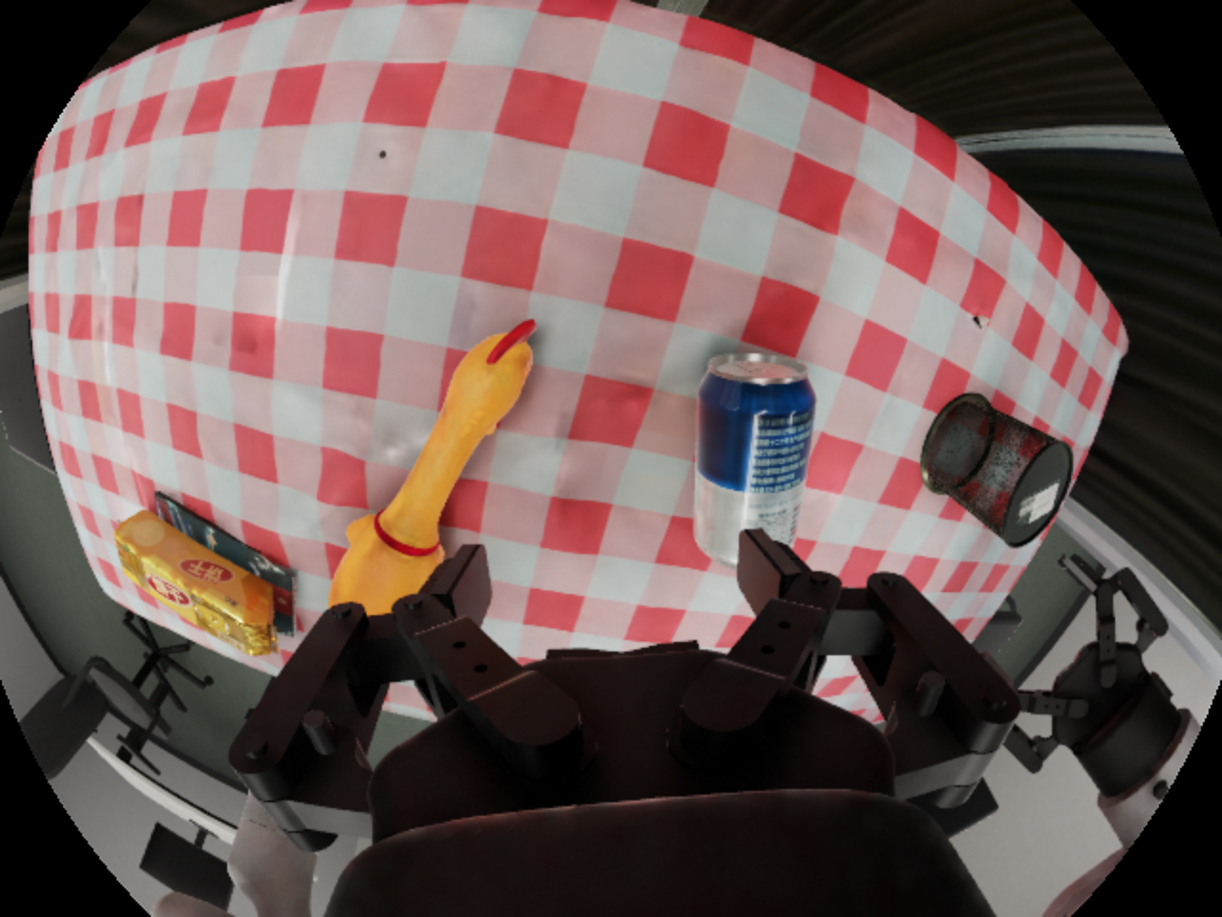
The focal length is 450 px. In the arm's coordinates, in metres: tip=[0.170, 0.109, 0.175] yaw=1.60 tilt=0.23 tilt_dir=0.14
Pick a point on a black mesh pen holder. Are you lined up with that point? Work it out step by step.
Black mesh pen holder: pixel (1026, 490)
Where the gripper would land: (598, 427)
Gap right in the image ≈ 0.270 m
Gap up in the image ≈ -0.020 m
Image right, in the arm's axes = (cos(yaw), sin(yaw)) = (cos(1.60), sin(1.60)) = (-0.029, 1.000)
Image up, in the arm's axes = (-sin(yaw), cos(yaw)) = (-1.000, -0.029)
Move = gap right × image right + gap up × image up = 0.270 × (-0.029, 1.000) + (-0.020) × (-1.000, -0.029) = (0.012, 0.271) m
New position = tip + move = (0.170, 0.109) + (0.012, 0.271) = (0.182, 0.380) m
Distance to move = √(0.012² + 0.271²) = 0.271 m
Lined up (within 0.02 m)? 0.271 ≥ 0.02, so no
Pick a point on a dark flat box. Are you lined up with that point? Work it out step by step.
Dark flat box: pixel (247, 560)
Where the gripper would land: (598, 427)
Gap right in the image ≈ -0.299 m
Gap up in the image ≈ -0.088 m
Image right, in the arm's axes = (cos(yaw), sin(yaw)) = (cos(1.60), sin(1.60)) = (-0.029, 1.000)
Image up, in the arm's axes = (-sin(yaw), cos(yaw)) = (-1.000, -0.029)
Move = gap right × image right + gap up × image up = -0.299 × (-0.029, 1.000) + (-0.088) × (-1.000, -0.029) = (0.097, -0.296) m
New position = tip + move = (0.170, 0.109) + (0.097, -0.296) = (0.267, -0.187) m
Distance to move = √(0.097² + (-0.296)²) = 0.311 m
Lined up (within 0.02 m)? 0.311 ≥ 0.02, so no
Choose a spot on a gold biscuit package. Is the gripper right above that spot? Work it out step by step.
Gold biscuit package: pixel (245, 604)
Where the gripper would land: (598, 427)
Gap right in the image ≈ -0.286 m
Gap up in the image ≈ -0.105 m
Image right, in the arm's axes = (cos(yaw), sin(yaw)) = (cos(1.60), sin(1.60)) = (-0.029, 1.000)
Image up, in the arm's axes = (-sin(yaw), cos(yaw)) = (-1.000, -0.029)
Move = gap right × image right + gap up × image up = -0.286 × (-0.029, 1.000) + (-0.105) × (-1.000, -0.029) = (0.113, -0.283) m
New position = tip + move = (0.170, 0.109) + (0.113, -0.283) = (0.283, -0.174) m
Distance to move = √(0.113² + (-0.283)²) = 0.305 m
Lined up (within 0.02 m)? 0.305 ≥ 0.02, so no
